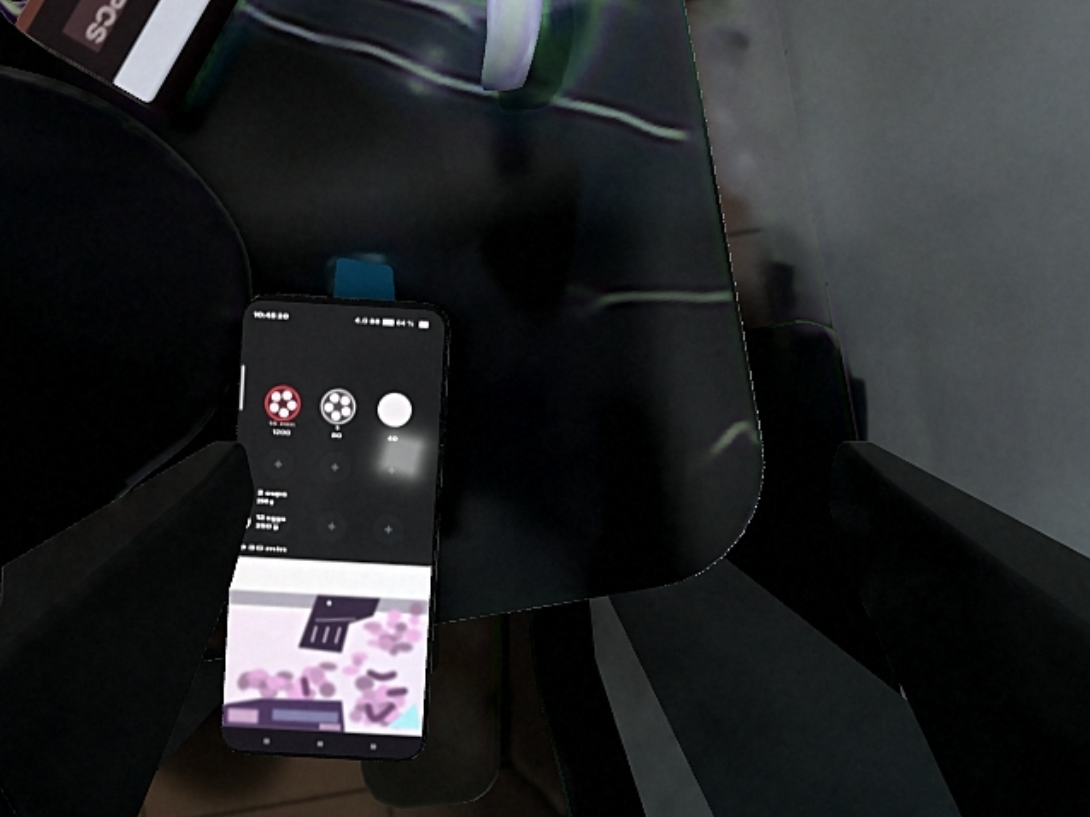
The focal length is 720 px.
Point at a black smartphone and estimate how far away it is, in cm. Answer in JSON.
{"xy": [296, 628], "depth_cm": 25.3}
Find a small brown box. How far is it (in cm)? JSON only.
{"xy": [113, 11], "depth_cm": 24.6}
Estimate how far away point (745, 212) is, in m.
0.91
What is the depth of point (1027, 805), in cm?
7.2
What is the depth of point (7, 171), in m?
0.25
